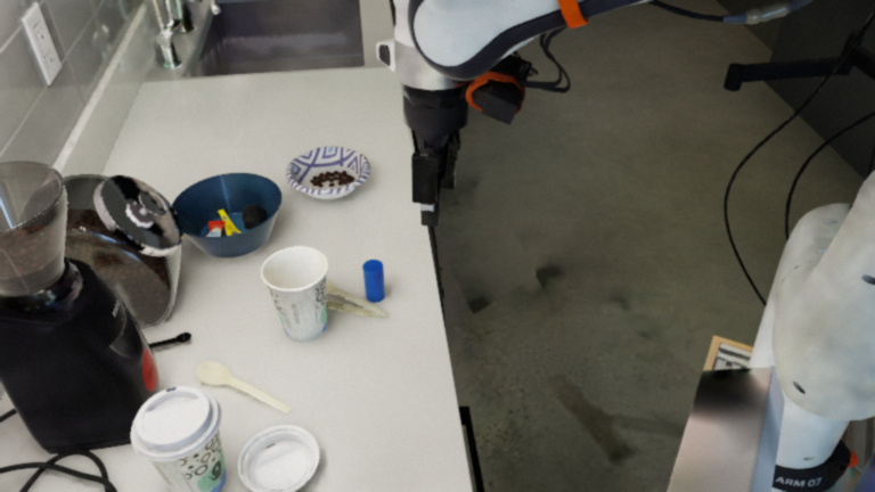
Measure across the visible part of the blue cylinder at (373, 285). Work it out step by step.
True size ≈ 6.6 cm
Opposite edges: (372, 259), (375, 302)
Size in the image = √((375 - 372)² + (302 - 259)²) = 43 px
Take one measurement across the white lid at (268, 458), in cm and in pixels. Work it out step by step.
True size ≈ 9.2 cm
Opposite edges: (239, 458), (318, 458)
Size in the image = 318 - 239 = 79 px
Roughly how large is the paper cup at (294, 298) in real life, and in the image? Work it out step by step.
True size ≈ 13.1 cm
Opposite edges: (294, 247), (294, 341)
Size in the image = 341 - 247 = 94 px
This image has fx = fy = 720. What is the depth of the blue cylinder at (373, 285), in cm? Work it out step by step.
Depth = focal length · true size / size in the image = 720 · 6.6 / 43 = 110.5 cm
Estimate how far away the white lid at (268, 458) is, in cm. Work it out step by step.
Depth = focal length · true size / size in the image = 720 · 9.2 / 79 = 83.8 cm
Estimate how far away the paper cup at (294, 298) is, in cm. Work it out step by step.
Depth = focal length · true size / size in the image = 720 · 13.1 / 94 = 100.3 cm
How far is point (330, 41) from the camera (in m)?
2.20
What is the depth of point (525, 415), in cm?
197.5
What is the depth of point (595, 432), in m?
1.93
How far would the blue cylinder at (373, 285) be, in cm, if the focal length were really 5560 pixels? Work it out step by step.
Depth = focal length · true size / size in the image = 5560 · 6.6 / 43 = 853.4 cm
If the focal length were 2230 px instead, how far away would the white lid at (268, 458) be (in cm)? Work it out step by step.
Depth = focal length · true size / size in the image = 2230 · 9.2 / 79 = 259.7 cm
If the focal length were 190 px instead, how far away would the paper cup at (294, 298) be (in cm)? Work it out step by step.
Depth = focal length · true size / size in the image = 190 · 13.1 / 94 = 26.5 cm
